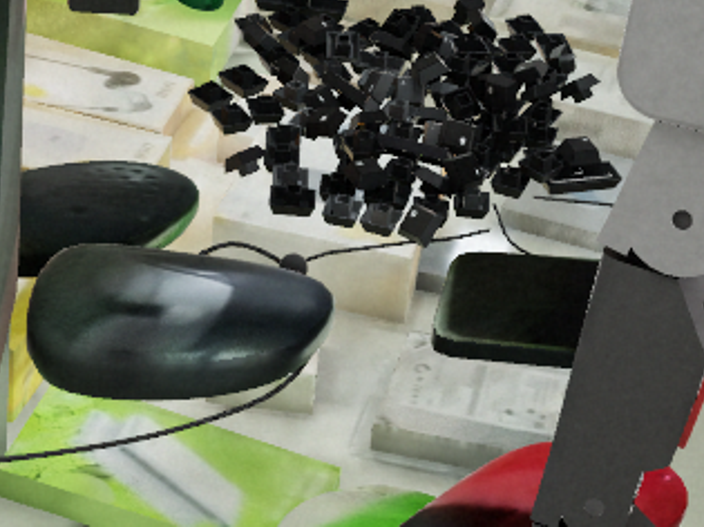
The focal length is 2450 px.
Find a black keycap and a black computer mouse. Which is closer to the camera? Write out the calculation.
Black keycap: at (363, 173), depth ≈ 120.6 cm
Black computer mouse: at (115, 295), depth ≈ 107.4 cm
Compare the depths: 107.4 < 120.6
Closer to the camera: black computer mouse
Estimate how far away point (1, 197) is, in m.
1.01
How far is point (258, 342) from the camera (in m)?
1.07
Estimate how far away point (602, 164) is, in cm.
126.6
